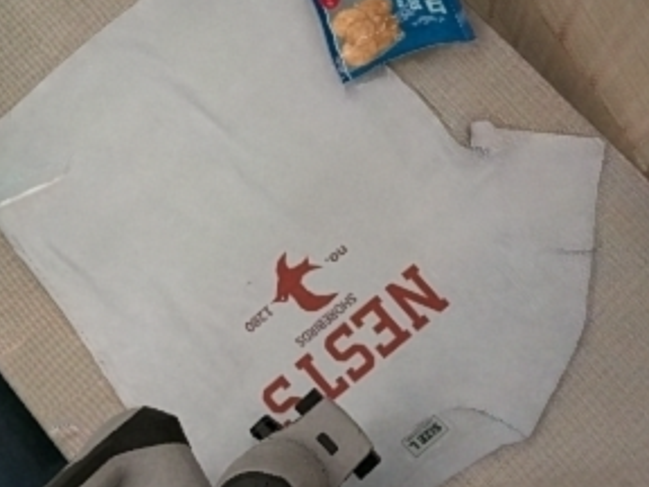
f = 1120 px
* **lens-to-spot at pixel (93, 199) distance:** 1.34 m
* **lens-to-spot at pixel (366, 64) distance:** 1.28 m
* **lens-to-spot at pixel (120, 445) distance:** 0.94 m
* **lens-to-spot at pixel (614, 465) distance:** 1.27 m
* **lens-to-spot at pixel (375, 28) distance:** 1.27 m
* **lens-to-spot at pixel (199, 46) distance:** 1.34 m
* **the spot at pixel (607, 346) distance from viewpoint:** 1.28 m
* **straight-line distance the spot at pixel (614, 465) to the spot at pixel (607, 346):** 0.13 m
